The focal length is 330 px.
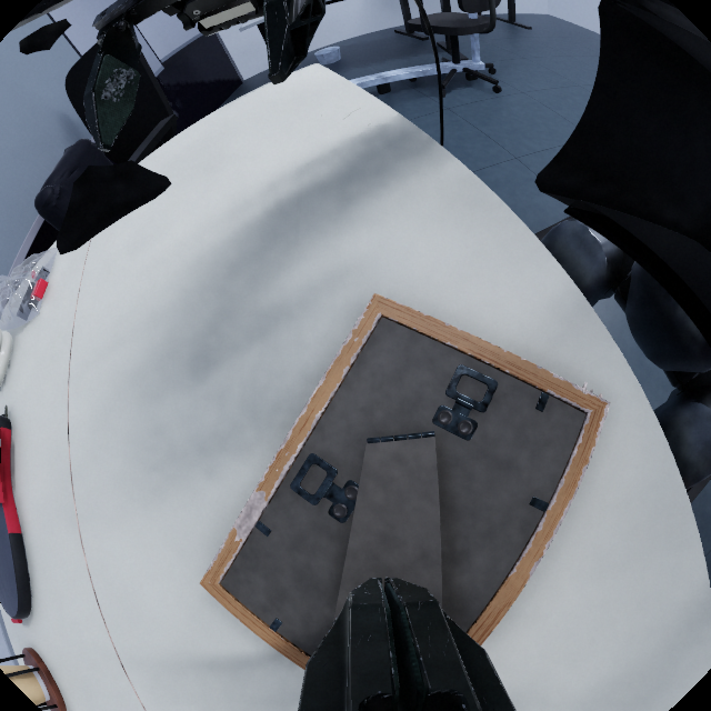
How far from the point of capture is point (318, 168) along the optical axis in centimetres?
24.1

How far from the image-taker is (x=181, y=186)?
11.72 inches

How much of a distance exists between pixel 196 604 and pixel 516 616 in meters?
0.178

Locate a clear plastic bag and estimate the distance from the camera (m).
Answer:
[26, 284], 0.311 m

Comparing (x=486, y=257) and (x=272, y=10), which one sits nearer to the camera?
(x=272, y=10)

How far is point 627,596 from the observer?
0.090 meters

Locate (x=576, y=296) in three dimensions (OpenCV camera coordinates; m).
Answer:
(0.124, -0.033, 0.153)

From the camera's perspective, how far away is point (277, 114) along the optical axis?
306 millimetres

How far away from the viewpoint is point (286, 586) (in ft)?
0.381

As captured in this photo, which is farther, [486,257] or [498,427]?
[486,257]

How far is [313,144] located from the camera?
25.7 cm

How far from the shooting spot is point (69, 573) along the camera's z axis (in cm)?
16.6

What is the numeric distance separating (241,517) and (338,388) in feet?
0.247

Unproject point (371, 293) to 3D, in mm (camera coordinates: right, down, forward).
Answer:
(9, -35, 184)

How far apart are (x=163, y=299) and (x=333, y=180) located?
0.166m

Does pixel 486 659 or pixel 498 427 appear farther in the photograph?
pixel 498 427

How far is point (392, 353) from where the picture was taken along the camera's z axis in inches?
5.62

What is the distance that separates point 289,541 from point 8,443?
17.41 inches
